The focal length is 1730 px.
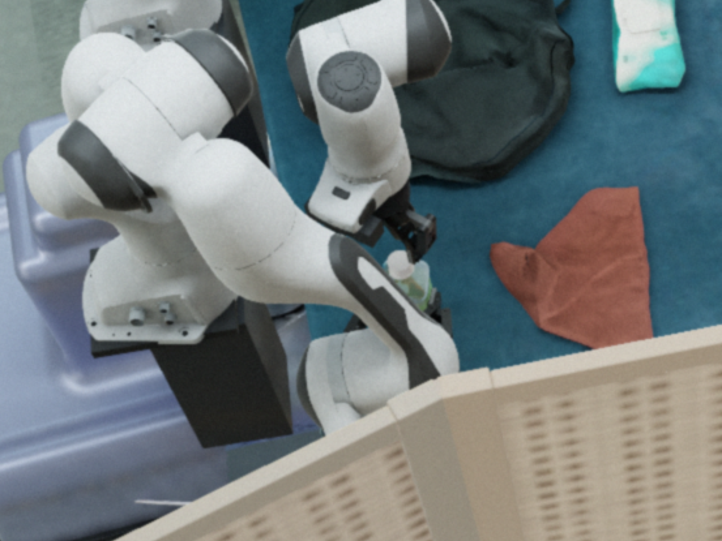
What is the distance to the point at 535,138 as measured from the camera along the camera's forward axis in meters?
2.38

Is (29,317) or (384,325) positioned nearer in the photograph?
(384,325)

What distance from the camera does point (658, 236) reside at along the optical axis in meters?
2.30

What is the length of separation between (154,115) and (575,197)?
805mm

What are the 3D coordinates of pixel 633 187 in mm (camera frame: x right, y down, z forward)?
(364, -112, 2342)

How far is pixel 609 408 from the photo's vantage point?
1.16 meters

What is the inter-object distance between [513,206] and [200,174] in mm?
746

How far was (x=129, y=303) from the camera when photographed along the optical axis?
2288 millimetres

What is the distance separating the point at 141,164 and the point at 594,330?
2.464 ft

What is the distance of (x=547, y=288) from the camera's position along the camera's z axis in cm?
226.5

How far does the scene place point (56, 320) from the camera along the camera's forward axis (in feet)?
8.55

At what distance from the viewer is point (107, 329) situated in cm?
234.4

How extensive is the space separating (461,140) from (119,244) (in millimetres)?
490

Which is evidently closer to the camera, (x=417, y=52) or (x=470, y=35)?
(x=417, y=52)

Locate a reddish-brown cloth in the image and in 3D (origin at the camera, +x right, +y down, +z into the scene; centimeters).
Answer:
(580, 278), at (28.5, 1.0, 227.6)

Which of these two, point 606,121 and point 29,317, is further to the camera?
point 29,317

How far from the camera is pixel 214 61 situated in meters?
1.74

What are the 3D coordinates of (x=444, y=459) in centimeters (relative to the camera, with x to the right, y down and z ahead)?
(5.6, 12.6, 116.2)
